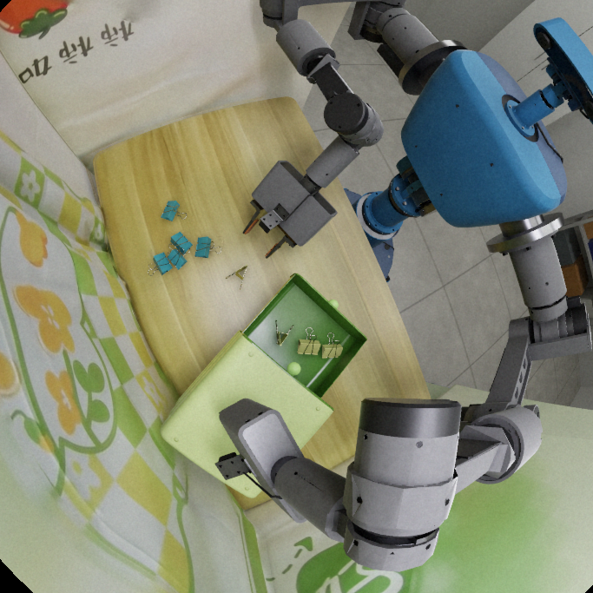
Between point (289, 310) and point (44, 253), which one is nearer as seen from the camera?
point (44, 253)

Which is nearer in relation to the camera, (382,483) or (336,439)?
(382,483)

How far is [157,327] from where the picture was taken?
1.892 ft

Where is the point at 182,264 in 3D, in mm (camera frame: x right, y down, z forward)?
(-254, -70, 598)

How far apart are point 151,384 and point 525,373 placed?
676 mm

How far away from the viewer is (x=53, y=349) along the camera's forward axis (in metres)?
0.206

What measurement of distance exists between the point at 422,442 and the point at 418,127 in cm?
52.1

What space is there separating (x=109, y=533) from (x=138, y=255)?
0.561 metres

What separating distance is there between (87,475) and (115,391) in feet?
0.496

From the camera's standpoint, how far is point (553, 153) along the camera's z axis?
0.293 metres

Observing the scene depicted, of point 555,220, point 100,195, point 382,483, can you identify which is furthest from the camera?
point 100,195

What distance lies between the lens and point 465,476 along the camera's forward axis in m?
0.140

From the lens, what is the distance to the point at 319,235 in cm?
67.9

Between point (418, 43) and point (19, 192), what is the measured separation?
69.0cm

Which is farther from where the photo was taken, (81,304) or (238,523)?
(238,523)

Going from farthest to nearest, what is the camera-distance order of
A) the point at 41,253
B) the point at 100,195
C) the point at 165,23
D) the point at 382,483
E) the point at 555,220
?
the point at 100,195 > the point at 165,23 > the point at 555,220 > the point at 41,253 > the point at 382,483

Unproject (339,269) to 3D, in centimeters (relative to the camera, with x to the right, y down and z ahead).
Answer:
(10.3, -6.5, 68.3)

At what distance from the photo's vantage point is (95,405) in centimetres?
24.3

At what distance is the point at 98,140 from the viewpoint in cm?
55.4

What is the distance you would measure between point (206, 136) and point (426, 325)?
4.967 ft

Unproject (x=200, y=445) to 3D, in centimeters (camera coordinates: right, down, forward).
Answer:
(-14.7, 22.6, 37.3)

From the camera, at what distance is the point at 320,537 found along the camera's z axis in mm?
415

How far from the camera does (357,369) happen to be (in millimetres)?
674
